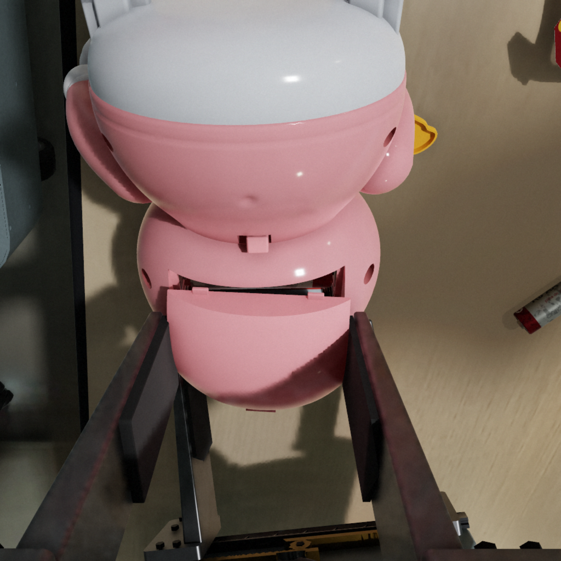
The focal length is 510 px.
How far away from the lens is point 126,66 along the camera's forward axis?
0.12 metres

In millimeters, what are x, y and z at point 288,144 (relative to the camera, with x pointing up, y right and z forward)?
(31, 2, 117)

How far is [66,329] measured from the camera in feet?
3.73

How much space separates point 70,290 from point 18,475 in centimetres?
58.6

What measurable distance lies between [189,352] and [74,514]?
0.07 metres

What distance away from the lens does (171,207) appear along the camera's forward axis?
0.462 ft

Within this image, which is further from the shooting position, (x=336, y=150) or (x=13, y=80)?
(x=13, y=80)

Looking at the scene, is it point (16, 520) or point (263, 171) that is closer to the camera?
point (263, 171)

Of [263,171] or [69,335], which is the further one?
[69,335]

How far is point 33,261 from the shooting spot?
105.2 cm

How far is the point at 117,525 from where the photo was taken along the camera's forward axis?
4.81 inches

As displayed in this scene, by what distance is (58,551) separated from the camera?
0.299 ft

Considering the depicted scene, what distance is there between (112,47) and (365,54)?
0.190 ft

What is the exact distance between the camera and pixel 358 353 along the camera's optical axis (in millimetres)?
149

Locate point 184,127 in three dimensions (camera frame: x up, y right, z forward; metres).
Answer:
(0.034, -0.021, 0.115)

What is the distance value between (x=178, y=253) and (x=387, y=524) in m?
0.10

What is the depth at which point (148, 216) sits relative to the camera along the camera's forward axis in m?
0.18
